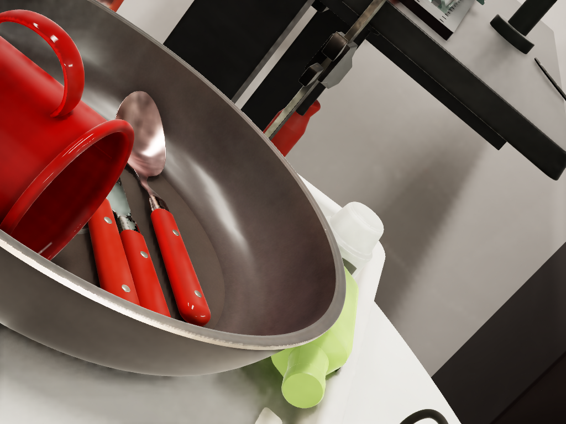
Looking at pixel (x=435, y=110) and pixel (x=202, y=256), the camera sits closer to pixel (x=202, y=256).
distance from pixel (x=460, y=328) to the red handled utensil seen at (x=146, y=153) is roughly 159.0 centimeters
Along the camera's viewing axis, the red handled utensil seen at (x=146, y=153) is 63.5 centimeters out.
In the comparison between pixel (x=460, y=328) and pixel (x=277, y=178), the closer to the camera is pixel (x=277, y=178).
